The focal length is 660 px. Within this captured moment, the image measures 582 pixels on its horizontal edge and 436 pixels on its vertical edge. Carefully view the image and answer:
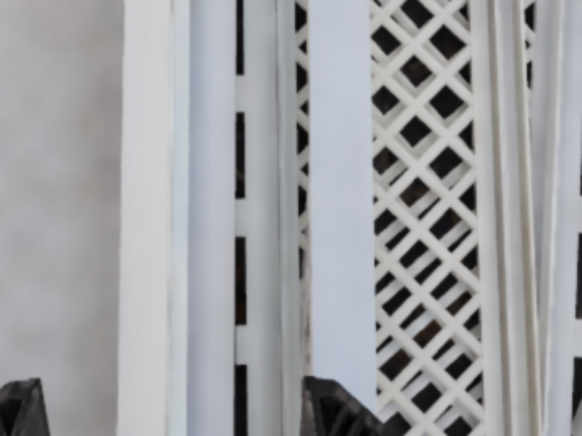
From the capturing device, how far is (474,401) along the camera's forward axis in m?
0.286

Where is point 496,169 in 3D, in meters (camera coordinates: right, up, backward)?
(0.083, 0.021, -0.282)

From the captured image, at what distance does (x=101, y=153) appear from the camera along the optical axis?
0.797 ft

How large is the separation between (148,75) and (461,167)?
0.191 m

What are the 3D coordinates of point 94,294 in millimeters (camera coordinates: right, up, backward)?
(-75, -28, -243)

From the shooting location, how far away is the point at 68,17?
24.1 cm

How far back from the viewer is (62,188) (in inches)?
9.49

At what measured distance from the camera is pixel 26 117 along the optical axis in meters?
0.239

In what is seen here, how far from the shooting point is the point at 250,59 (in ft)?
0.898

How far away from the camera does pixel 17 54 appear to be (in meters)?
0.239

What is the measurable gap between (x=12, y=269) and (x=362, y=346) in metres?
0.131

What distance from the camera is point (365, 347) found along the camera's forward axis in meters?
0.232

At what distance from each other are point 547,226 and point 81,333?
0.196 metres

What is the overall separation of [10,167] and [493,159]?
0.642 ft

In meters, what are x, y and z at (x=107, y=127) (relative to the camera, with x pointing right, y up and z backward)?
(-0.071, 0.035, -0.243)

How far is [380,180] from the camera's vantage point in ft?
0.944
